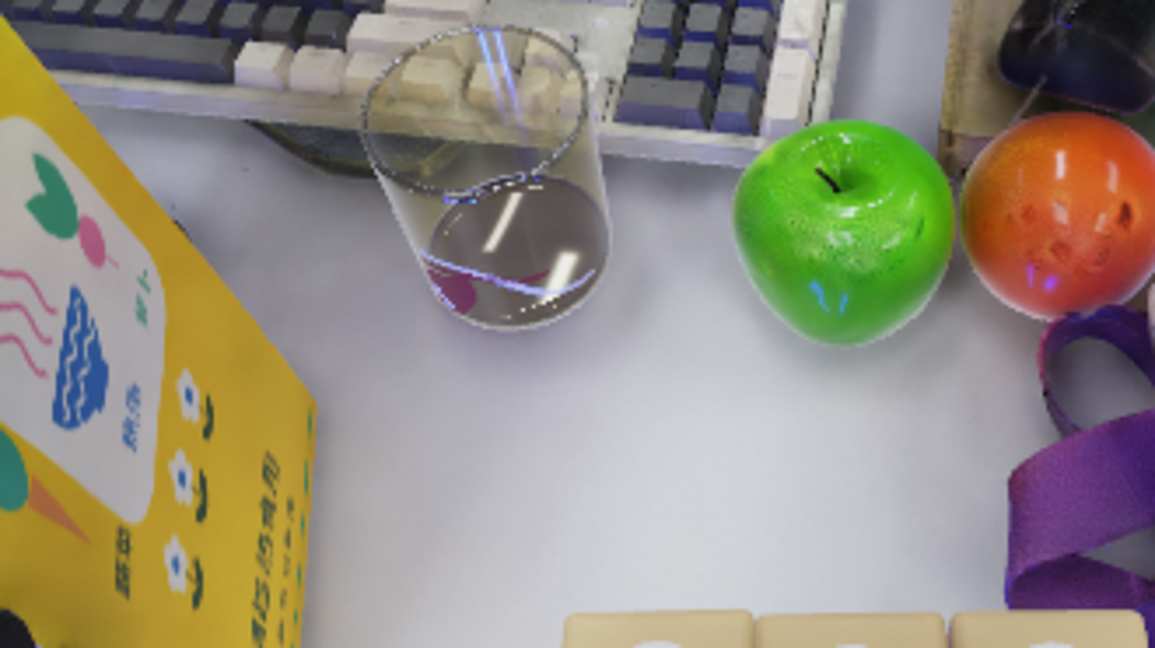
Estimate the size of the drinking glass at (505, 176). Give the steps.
Physical size ~ 11.3 cm
Opposite edges: (437, 35), (571, 311)
Apparent size = sqrt((571 - 437)**2 + (311 - 35)**2) = 307 px
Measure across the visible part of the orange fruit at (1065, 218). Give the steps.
Physical size ~ 6.9 cm
Opposite edges: (1065, 112), (1065, 311)
Apparent size = 311 - 112 = 199 px
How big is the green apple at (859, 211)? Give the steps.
Physical size ~ 8.0 cm
Opposite edges: (766, 306), (923, 148)
Apparent size = sqrt((923 - 766)**2 + (306 - 148)**2) = 223 px
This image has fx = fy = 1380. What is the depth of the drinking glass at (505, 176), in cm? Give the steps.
Distance = focal length * physical size / apparent size = 1380 * 11.3 / 307 = 50.8 cm
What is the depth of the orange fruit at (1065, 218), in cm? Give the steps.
Distance = focal length * physical size / apparent size = 1380 * 6.9 / 199 = 47.8 cm
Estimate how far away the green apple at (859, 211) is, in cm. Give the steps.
Distance = focal length * physical size / apparent size = 1380 * 8.0 / 223 = 49.5 cm
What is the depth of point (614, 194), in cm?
56.5
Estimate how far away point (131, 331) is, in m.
0.37
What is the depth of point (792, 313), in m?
0.49
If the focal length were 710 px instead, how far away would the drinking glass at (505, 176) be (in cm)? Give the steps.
Distance = focal length * physical size / apparent size = 710 * 11.3 / 307 = 26.1 cm
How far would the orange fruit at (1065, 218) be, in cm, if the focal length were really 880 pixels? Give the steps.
Distance = focal length * physical size / apparent size = 880 * 6.9 / 199 = 30.5 cm
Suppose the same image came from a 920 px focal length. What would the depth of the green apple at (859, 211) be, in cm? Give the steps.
Distance = focal length * physical size / apparent size = 920 * 8.0 / 223 = 33.0 cm
